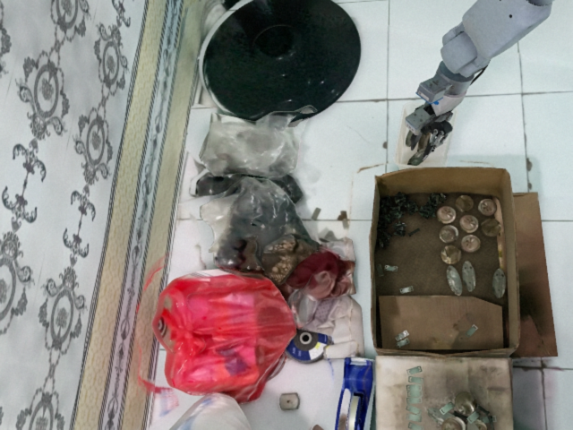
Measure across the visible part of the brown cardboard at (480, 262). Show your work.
True size ~ 37.8 cm
Edges: (369, 265), (545, 261)
Size in pixels = sqrt((545 - 369)**2 + (265 - 261)**2) = 176 px
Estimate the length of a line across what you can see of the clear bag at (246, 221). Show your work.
True size ~ 20.5 cm
Edges: (211, 228), (297, 212)
Size in pixels = sqrt((297 - 211)**2 + (228 - 212)**2) = 87 px
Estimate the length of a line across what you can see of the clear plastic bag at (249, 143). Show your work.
True size ~ 24.6 cm
Edges: (201, 147), (300, 140)
Size in pixels = sqrt((300 - 201)**2 + (147 - 140)**2) = 99 px
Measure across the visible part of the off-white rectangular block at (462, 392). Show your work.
True size ~ 25.5 cm
Edges: (375, 392), (513, 392)
Size in pixels = 513 - 375 = 138 px
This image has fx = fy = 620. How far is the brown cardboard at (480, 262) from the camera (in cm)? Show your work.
Distance from the camera = focal length * true size / size in pixels = 620 * 37.8 / 176 = 133.2 cm
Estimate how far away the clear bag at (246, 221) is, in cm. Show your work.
Distance from the camera = focal length * true size / size in pixels = 620 * 20.5 / 87 = 146.1 cm
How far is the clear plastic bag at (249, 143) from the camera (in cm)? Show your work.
Distance from the camera = focal length * true size / size in pixels = 620 * 24.6 / 99 = 154.1 cm
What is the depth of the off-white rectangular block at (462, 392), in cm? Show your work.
Distance from the camera = focal length * true size / size in pixels = 620 * 25.5 / 138 = 114.6 cm
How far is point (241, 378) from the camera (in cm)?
127.4
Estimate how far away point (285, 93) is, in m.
1.58
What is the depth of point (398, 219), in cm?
143.4
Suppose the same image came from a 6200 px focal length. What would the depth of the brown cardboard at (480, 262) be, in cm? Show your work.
Distance from the camera = focal length * true size / size in pixels = 6200 * 37.8 / 176 = 1331.6 cm
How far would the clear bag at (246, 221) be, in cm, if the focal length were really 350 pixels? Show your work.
Distance from the camera = focal length * true size / size in pixels = 350 * 20.5 / 87 = 82.5 cm
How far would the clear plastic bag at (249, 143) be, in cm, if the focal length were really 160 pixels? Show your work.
Distance from the camera = focal length * true size / size in pixels = 160 * 24.6 / 99 = 39.8 cm
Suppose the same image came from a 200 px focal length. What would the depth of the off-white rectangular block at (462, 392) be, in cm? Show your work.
Distance from the camera = focal length * true size / size in pixels = 200 * 25.5 / 138 = 37.0 cm
